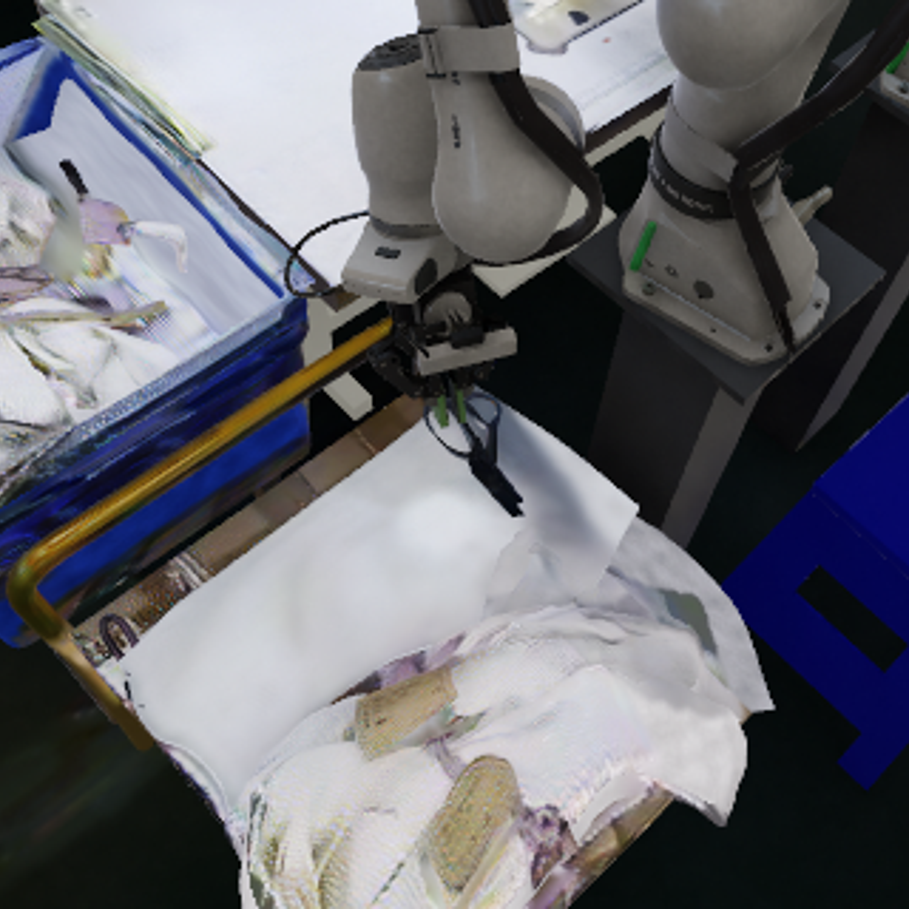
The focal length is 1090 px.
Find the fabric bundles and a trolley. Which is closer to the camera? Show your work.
Fabric bundles: at (316, 828), depth: about 94.1 cm
Trolley: at (183, 464), depth: about 103.9 cm
Compare the depths: 94.1 < 103.9
Closer: fabric bundles
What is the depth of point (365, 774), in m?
0.97
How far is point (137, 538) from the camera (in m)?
1.13
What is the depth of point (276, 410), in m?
1.09
